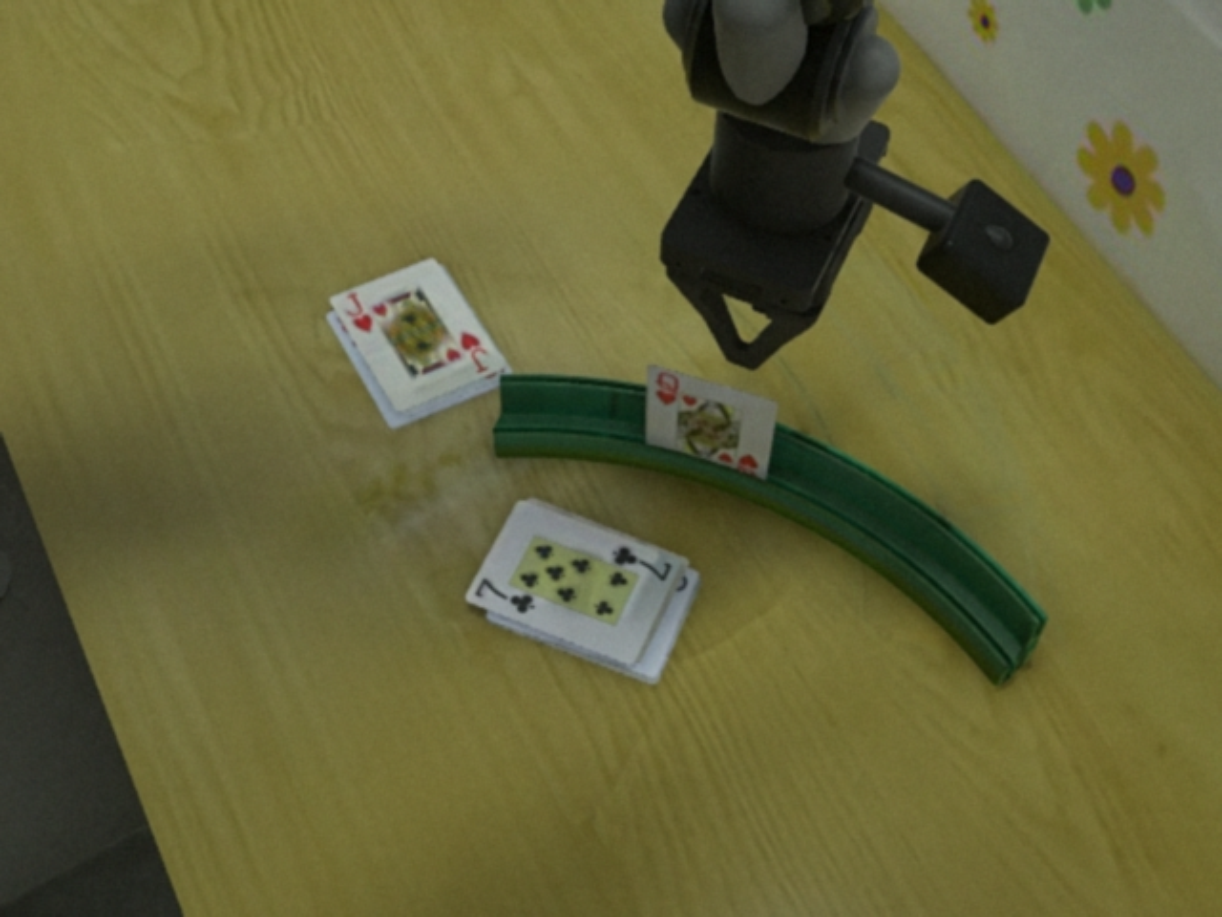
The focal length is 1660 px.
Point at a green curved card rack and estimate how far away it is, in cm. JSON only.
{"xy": [606, 432], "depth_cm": 83.2}
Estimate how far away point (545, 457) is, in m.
0.843
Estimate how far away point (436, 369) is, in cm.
86.7
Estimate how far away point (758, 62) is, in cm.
54.0
